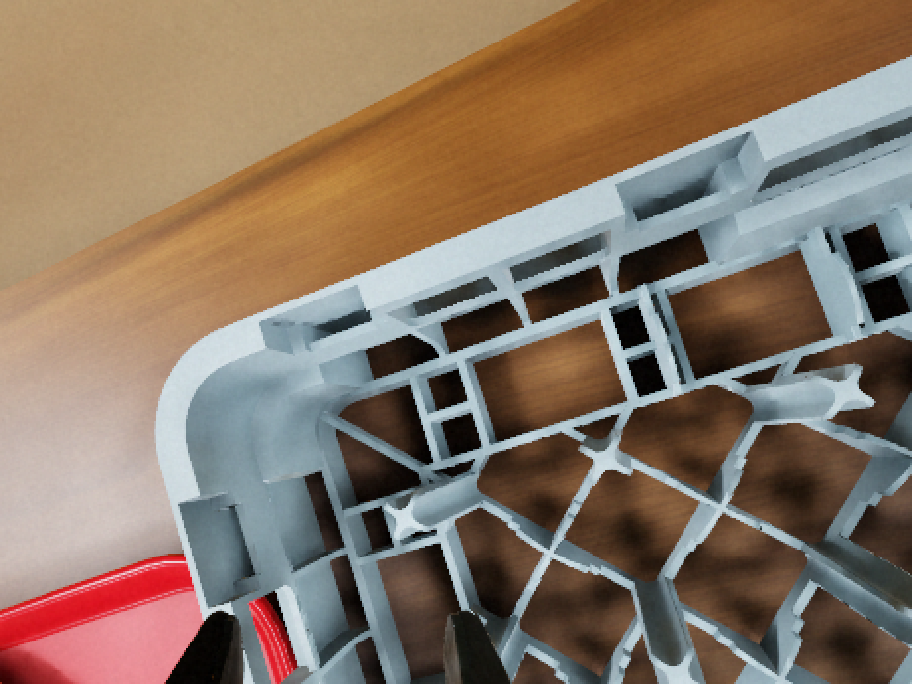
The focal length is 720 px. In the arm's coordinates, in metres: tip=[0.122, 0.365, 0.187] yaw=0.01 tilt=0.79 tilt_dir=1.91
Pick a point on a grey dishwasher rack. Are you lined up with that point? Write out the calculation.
Grey dishwasher rack: at (238, 382)
Spot straight below the gripper: (494, 517)
Gap right in the picture ≈ -0.066 m
Gap up in the picture ≈ 0.047 m
Picture right, in the arm's axes = (cos(yaw), sin(yaw)) = (cos(0.01), sin(0.01)) = (1.000, 0.010)
Picture up, in the arm's axes = (-sin(yaw), cos(yaw)) = (-0.010, 1.000)
Move = gap right × picture right + gap up × picture up = -0.066 × (1.000, 0.010) + 0.047 × (-0.010, 1.000) = (-0.066, 0.046) m
Target = tip + move = (0.122, 0.365) + (-0.066, 0.046) = (0.056, 0.411) m
Length of the move = √((-0.066)² + 0.046²) = 0.080 m
Lined up (within 0.02 m)? 0.080 ≥ 0.02, so no
